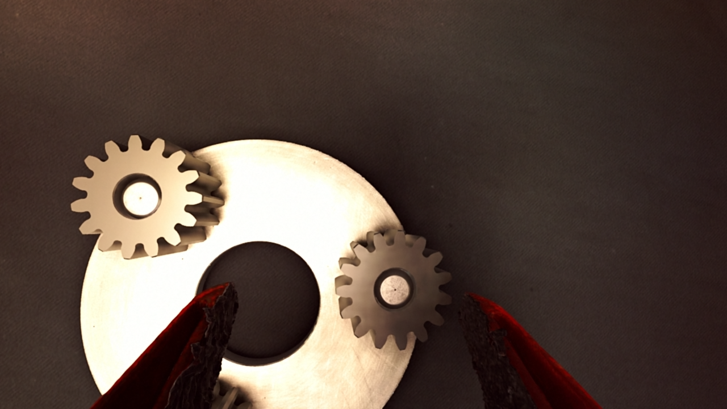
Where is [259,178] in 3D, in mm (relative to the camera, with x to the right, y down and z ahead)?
(-44, -11, 147)

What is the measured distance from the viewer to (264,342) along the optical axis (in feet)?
0.496

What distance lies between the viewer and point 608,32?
17.6cm

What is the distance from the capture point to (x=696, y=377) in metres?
0.170

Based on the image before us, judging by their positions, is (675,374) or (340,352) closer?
(340,352)

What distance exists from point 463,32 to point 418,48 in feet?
0.078

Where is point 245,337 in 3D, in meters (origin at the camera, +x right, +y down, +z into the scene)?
(-0.051, 0.058, 0.151)

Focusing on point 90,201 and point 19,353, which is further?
point 19,353

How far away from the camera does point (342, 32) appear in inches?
6.39

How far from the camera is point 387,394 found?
14.7cm

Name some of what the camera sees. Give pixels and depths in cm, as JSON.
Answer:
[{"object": "metal gear", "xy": [187, 207], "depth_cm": 12.0}]

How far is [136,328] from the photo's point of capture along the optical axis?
13.9 cm

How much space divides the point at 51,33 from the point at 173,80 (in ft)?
0.178

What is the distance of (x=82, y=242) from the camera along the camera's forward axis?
146 millimetres

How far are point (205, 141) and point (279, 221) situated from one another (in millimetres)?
49

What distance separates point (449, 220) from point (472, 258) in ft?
0.069

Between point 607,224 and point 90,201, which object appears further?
point 607,224

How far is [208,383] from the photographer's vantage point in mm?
72
